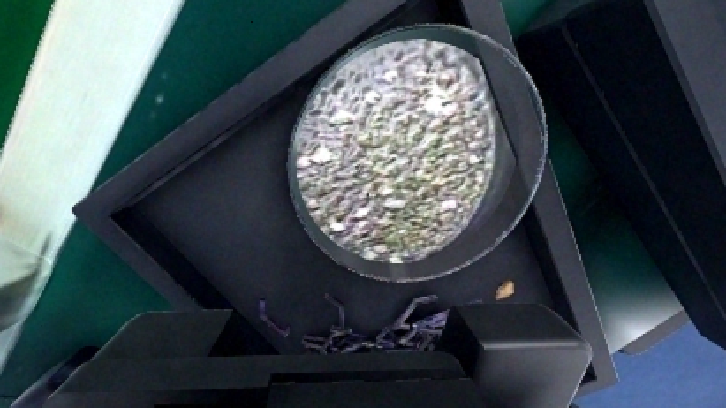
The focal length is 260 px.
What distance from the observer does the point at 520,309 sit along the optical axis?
53 millimetres

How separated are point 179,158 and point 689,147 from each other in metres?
0.216

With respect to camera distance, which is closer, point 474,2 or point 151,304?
point 474,2

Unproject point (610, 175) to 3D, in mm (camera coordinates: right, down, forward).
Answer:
(143, -16, 171)

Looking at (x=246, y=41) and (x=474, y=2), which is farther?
(x=246, y=41)

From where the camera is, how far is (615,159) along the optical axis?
0.514ft

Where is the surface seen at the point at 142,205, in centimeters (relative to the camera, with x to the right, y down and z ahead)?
(-13.0, 0.1, 14.0)

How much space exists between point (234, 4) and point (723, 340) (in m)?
0.391

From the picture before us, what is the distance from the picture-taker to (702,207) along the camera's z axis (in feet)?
0.449

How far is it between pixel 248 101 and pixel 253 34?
46mm

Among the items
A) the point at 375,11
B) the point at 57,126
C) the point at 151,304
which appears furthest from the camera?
the point at 151,304

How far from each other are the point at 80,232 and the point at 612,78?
29.8 centimetres

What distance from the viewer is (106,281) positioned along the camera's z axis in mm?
167

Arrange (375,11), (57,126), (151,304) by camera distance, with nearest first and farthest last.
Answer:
(375,11) < (57,126) < (151,304)

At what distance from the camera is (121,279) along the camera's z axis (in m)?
0.168

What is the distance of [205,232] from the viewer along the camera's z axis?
0.150m

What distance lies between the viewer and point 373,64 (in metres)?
0.116

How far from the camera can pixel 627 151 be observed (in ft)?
0.475

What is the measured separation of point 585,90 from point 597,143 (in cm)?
3.8

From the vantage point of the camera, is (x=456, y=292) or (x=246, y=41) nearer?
(x=246, y=41)

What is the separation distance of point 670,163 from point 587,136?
37mm

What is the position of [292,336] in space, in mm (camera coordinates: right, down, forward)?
(-54, 97, 183)

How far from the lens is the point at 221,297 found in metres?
0.164
